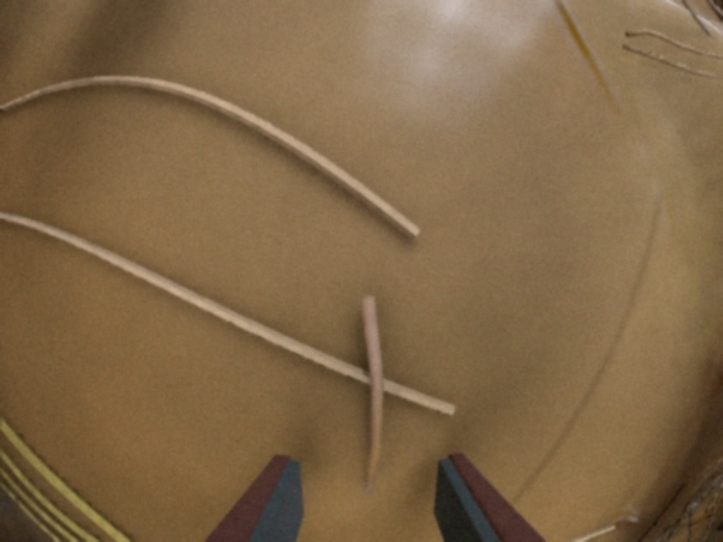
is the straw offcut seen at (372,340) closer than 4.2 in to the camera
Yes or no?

yes

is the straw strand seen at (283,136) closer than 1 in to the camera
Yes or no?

no

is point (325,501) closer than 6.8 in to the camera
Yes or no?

yes

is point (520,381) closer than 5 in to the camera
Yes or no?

yes

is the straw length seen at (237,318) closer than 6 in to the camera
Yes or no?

yes

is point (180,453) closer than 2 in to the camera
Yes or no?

no

